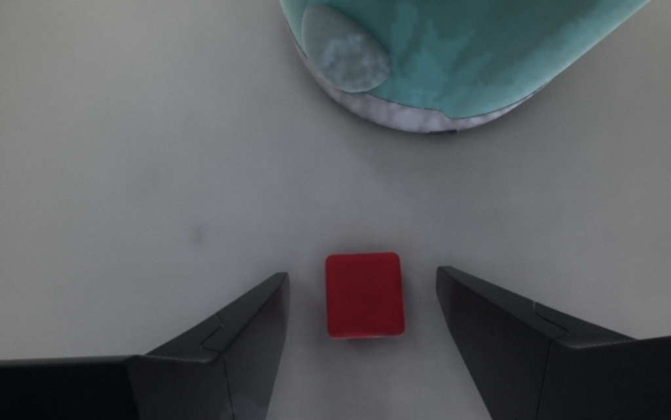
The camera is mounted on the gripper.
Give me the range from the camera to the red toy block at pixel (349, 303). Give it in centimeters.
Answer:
Roughly 10.0 cm.
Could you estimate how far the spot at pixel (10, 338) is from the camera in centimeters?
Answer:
Roughly 12.4 cm.
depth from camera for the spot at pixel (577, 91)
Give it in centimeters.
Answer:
Roughly 14.3 cm.
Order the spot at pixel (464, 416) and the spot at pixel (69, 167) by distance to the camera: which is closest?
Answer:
The spot at pixel (464, 416).
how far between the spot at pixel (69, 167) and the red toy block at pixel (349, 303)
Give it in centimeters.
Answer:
Roughly 13.5 cm.
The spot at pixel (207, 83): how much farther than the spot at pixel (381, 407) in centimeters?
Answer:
Roughly 2.8 cm.
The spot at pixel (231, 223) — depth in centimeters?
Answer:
Roughly 13.3 cm.
